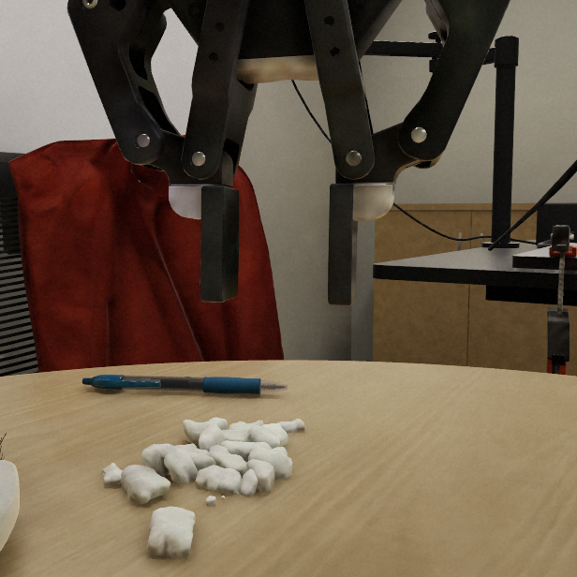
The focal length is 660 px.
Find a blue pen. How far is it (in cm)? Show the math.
Location: (167, 384)
Endpoints: (82, 382), (287, 386)
Apparent size = √((287 - 82)² + (386 - 382)²) = 205 px
Real size ≈ 14.4 cm
Distance from the camera = focal length · real size / apparent size = 660 · 14.4 / 205 = 46.4 cm
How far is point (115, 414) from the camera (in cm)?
40.9
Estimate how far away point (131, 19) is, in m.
0.208
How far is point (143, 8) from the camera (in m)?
0.211
